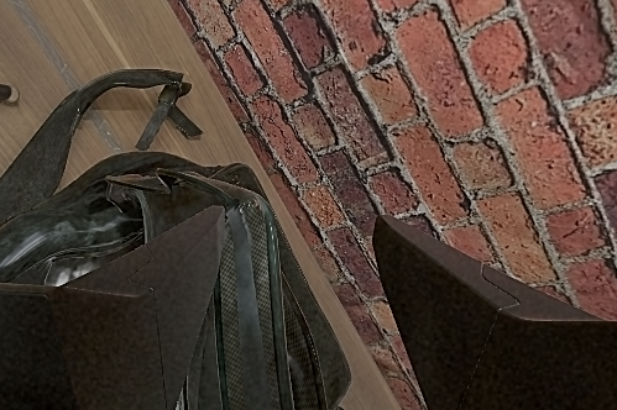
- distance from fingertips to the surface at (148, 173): 29 centimetres
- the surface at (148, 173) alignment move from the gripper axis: left: 14 centimetres; down: 8 centimetres
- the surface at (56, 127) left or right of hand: left
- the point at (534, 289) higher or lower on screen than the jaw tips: lower
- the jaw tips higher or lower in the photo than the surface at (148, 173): lower
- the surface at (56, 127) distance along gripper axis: 29 centimetres
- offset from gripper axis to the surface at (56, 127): left: 26 centimetres; down: 4 centimetres
